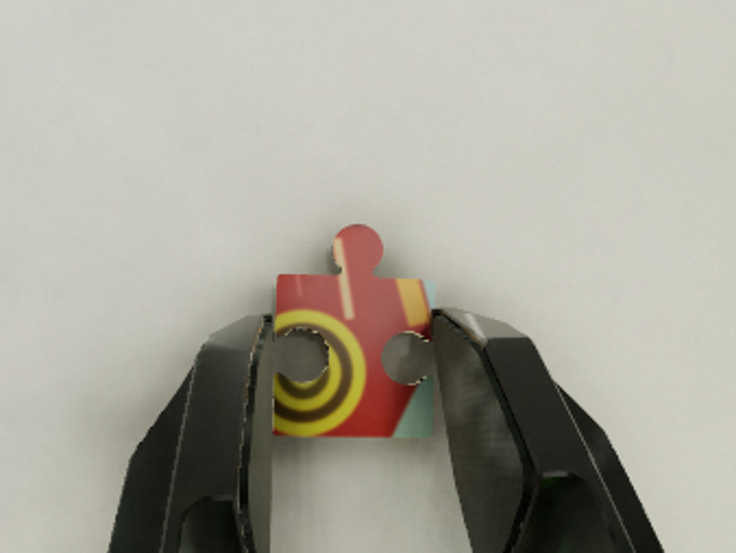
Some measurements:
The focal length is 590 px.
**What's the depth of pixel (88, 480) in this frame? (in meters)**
~0.101 meters

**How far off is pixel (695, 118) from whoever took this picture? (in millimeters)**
~131 millimeters

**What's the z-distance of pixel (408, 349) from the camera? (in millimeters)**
~113 millimeters

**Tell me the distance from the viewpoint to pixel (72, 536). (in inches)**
~3.9 inches

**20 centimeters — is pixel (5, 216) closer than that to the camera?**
yes

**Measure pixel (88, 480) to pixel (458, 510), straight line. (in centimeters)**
~7.3 centimeters

